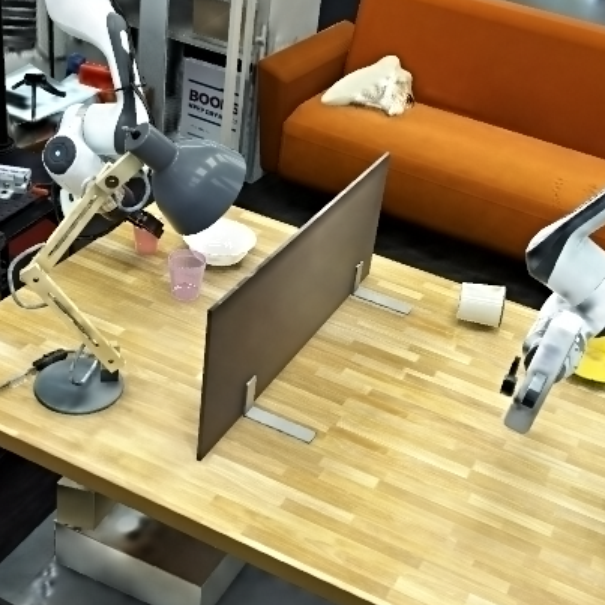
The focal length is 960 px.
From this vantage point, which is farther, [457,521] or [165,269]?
[165,269]

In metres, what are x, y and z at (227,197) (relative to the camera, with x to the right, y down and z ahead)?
(-0.112, -0.158, 1.432)

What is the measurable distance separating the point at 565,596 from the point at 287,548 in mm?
410

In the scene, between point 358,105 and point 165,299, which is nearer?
point 165,299

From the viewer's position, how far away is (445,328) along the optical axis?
1.949 meters

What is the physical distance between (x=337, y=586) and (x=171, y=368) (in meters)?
0.545

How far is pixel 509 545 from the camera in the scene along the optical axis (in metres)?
1.466

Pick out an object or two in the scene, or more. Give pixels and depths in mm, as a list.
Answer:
- white crumpled cloth (383, 87): 3738 mm
- purple cup (180, 273): 1875 mm
- dark wooden divider board (325, 245): 1750 mm
- white mug (482, 304): 1927 mm
- desk lamp (191, 174): 1415 mm

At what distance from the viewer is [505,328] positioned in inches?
77.78

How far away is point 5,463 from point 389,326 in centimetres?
115.5

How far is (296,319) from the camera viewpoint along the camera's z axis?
1.741m

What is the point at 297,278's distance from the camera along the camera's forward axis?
5.495 ft

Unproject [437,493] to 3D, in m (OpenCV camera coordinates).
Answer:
(0.218, 0.307, 1.544)

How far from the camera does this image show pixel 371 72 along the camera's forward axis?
3.784m

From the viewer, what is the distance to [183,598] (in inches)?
77.97

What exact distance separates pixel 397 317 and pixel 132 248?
58.7 cm

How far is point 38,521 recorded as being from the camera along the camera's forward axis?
2342 millimetres

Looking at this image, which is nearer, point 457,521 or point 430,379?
point 457,521
